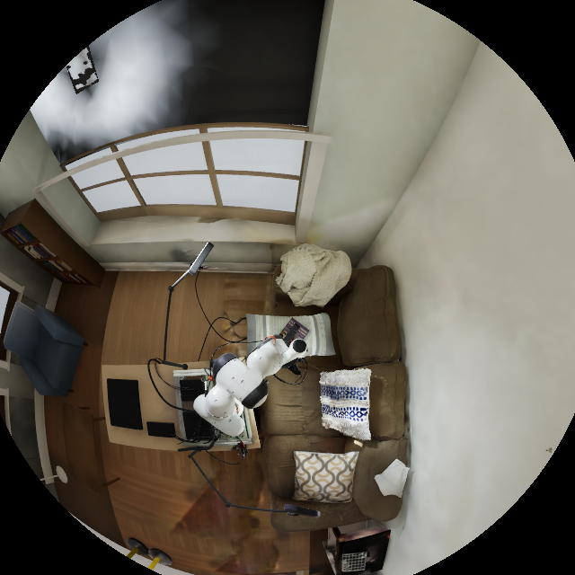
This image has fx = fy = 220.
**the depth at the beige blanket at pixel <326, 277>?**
1.52 metres

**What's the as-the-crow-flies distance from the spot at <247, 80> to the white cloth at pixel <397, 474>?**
2.58 metres

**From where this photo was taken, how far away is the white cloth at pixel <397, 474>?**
0.87 metres

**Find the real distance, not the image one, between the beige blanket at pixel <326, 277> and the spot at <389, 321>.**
0.54 metres

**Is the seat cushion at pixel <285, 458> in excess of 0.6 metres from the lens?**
Yes

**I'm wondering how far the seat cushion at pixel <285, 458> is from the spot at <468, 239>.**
1.78 metres

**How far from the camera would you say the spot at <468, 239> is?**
0.75 metres

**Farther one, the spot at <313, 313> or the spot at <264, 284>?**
The spot at <264, 284>

